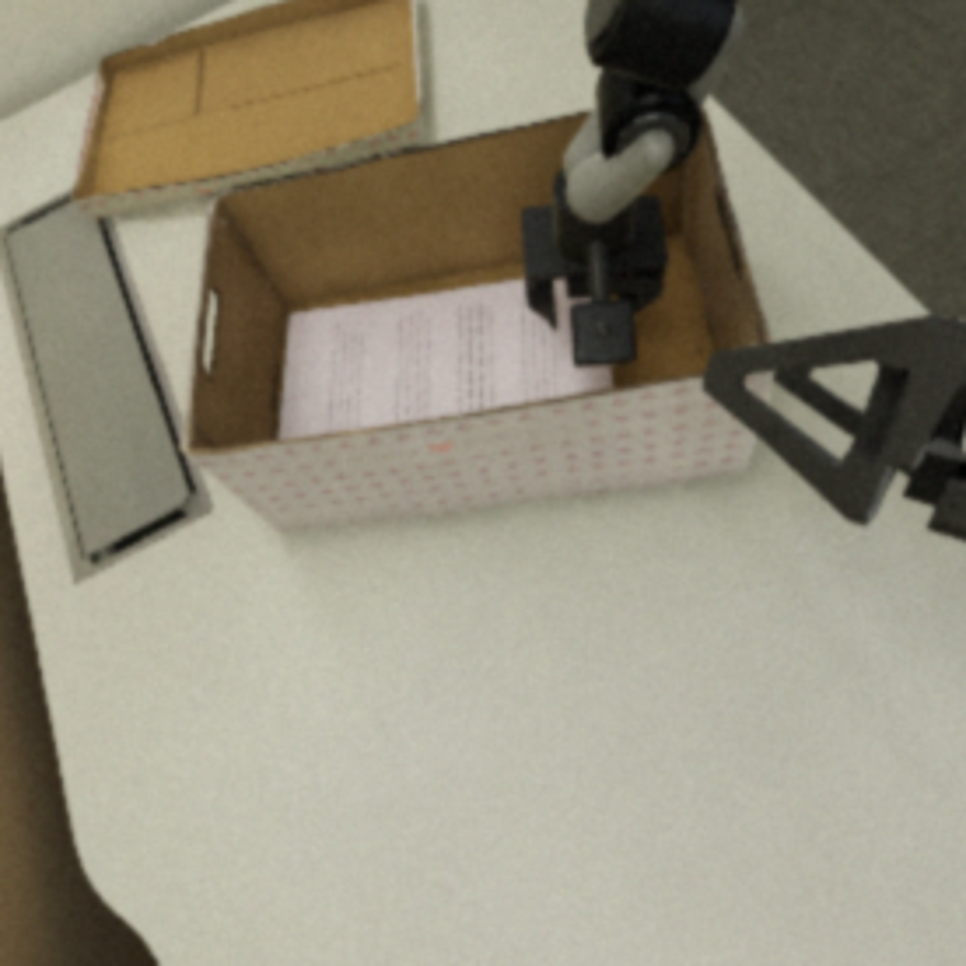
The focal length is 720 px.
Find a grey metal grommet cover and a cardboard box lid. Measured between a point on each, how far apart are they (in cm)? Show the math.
Grey metal grommet cover: at (54, 250), depth ~ 82.0 cm
Cardboard box lid: at (316, 96), depth ~ 82.2 cm
Difference across the image ~ 34.5 cm
Depth difference = 82.2 - 82.0 = 0.2 cm
Total distance = sqrt(difference across the image**2 + depth difference**2) = sqrt(34.5**2 + 0.2**2) = 34.5 cm
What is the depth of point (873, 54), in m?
1.660
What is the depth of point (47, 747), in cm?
63.3
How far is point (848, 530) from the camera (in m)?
0.533
